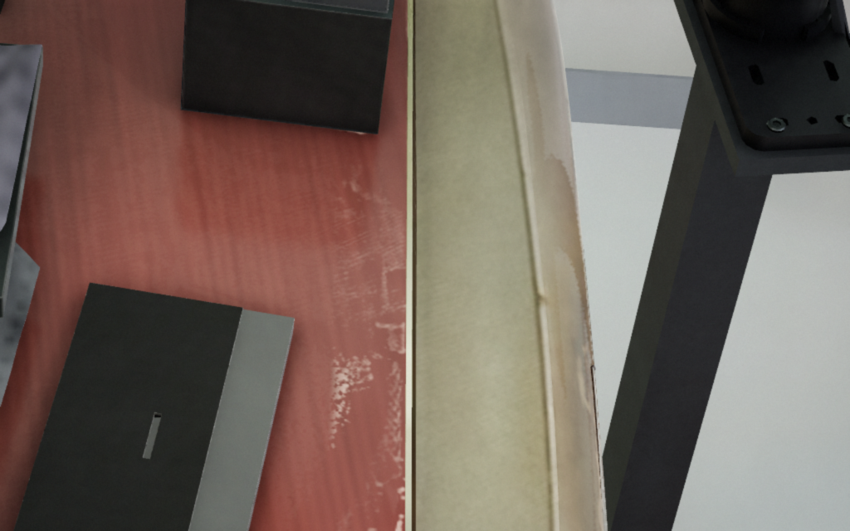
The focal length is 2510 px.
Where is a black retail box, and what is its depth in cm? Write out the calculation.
Pixel: (244, 44)
Endpoints: (183, 42), (385, 67)
Size in pixels = sqrt((385 - 183)^2 + (67 - 42)^2) = 204 px
Actual size ≈ 10.0 cm
Distance from the camera = focal length * actual size / size in pixels = 2510 * 10.0 / 204 = 123.0 cm
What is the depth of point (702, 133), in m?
1.372
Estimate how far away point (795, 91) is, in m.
1.273
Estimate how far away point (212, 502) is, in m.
1.080
